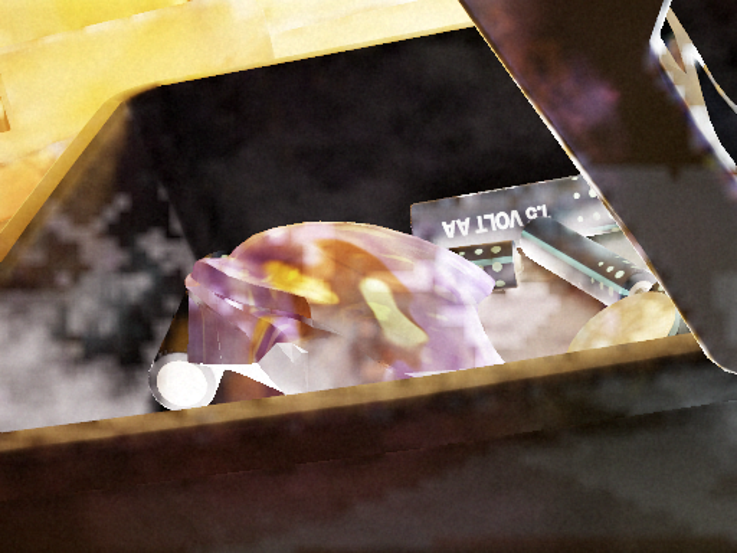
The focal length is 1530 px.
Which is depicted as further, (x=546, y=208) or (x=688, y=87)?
(x=546, y=208)

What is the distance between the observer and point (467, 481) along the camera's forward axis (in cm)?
21.4

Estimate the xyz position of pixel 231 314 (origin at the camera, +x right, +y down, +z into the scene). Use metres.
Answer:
(-0.026, 0.007, 0.290)

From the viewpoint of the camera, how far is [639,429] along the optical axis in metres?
0.208

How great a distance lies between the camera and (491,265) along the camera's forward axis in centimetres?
32.7

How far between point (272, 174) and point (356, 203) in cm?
2.1

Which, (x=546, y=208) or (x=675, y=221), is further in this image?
(x=546, y=208)

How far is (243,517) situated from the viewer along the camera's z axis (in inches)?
8.68

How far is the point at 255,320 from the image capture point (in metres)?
0.286

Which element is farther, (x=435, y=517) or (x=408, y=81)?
(x=408, y=81)

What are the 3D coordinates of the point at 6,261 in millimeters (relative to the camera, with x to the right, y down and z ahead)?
(-66, -3, 278)

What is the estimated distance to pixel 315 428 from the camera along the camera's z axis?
0.665 ft

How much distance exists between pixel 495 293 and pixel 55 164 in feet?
0.321

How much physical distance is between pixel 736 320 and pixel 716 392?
0.177ft

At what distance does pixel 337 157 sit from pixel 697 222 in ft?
0.738

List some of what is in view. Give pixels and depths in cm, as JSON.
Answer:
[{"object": "battery", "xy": [563, 258], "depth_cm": 32.1}]

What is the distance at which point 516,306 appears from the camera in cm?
32.3

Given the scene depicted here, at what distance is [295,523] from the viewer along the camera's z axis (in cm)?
22.0
